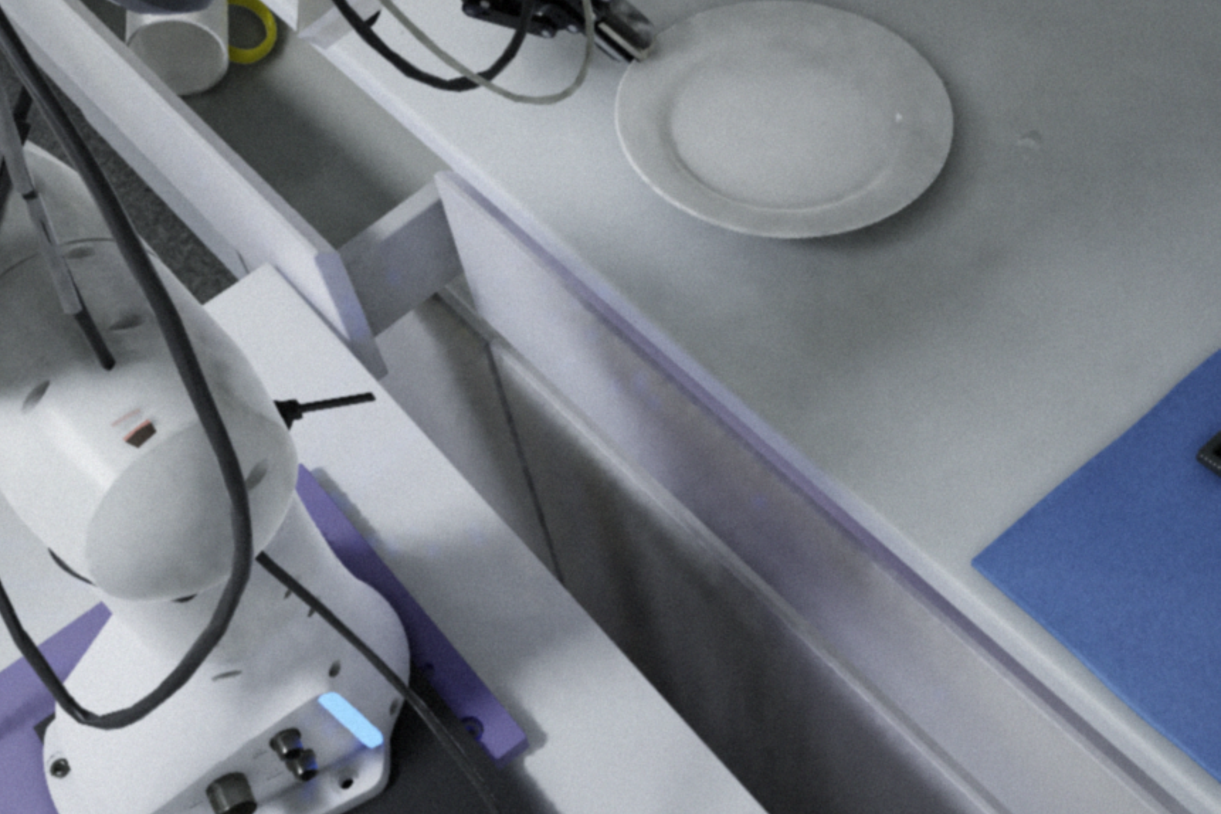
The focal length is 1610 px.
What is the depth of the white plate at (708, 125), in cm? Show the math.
Physical span ≈ 18.8 cm
Opposite edges: (615, 119), (952, 119)
Apparent span = 952 - 615 = 337 px
Depth = focal length × physical span / apparent span = 1610 × 18.8 / 337 = 89.8 cm
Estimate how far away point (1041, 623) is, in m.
0.748
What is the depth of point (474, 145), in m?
0.973
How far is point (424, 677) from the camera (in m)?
0.936
